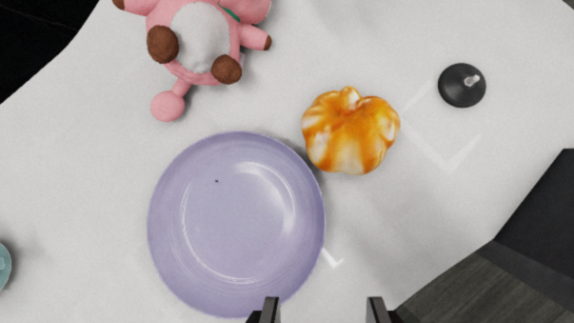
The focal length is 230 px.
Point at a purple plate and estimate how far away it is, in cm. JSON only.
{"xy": [266, 208], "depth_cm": 27.0}
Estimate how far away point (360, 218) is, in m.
0.270
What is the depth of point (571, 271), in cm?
18.4
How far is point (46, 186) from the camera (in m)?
0.287
